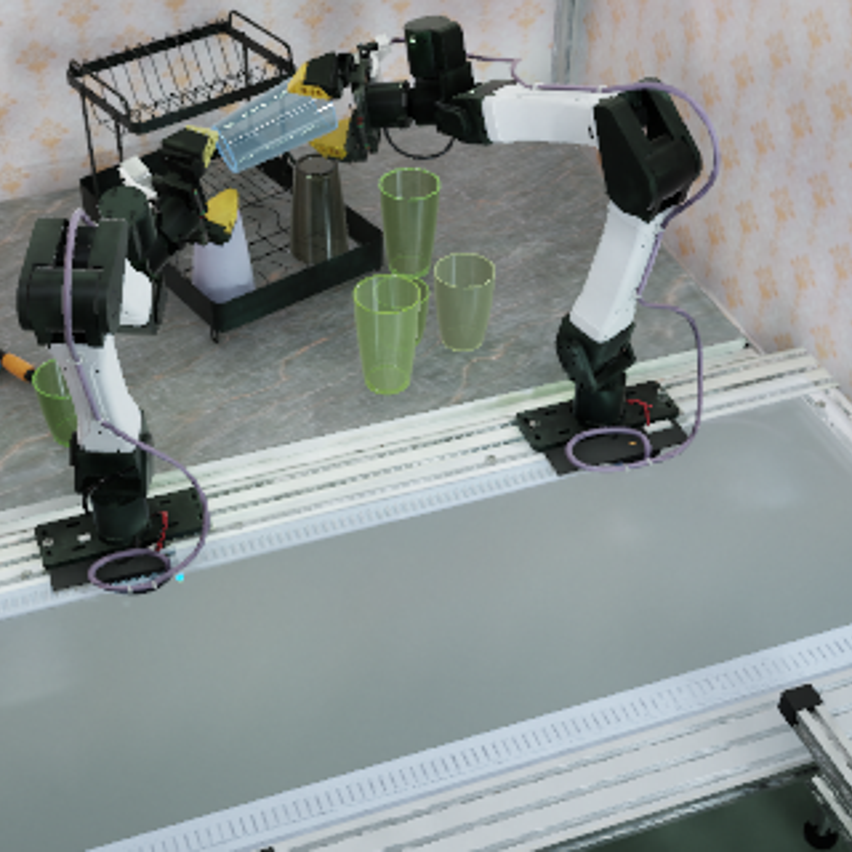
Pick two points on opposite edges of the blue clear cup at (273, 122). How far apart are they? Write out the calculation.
Physical size ≈ 7.5 cm
Endpoints: (260, 96), (288, 151)
Size in the image = √((288 - 260)² + (151 - 96)²) = 62 px
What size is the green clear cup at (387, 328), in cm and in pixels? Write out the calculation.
Physical size ≈ 15.1 cm
Endpoints: (387, 274), (387, 393)
Size in the image = 393 - 274 = 119 px
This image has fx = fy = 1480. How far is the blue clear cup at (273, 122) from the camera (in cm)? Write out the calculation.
Distance from the camera = focal length · physical size / size in the image = 1480 · 7.5 / 62 = 179.0 cm
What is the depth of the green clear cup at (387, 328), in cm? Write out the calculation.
Distance from the camera = focal length · physical size / size in the image = 1480 · 15.1 / 119 = 187.8 cm
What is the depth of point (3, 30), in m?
2.14
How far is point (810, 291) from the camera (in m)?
1.92
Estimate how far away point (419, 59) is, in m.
1.75
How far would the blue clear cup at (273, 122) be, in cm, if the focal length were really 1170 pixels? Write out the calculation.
Distance from the camera = focal length · physical size / size in the image = 1170 · 7.5 / 62 = 141.5 cm
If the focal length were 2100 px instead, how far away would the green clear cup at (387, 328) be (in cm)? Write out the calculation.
Distance from the camera = focal length · physical size / size in the image = 2100 · 15.1 / 119 = 266.5 cm
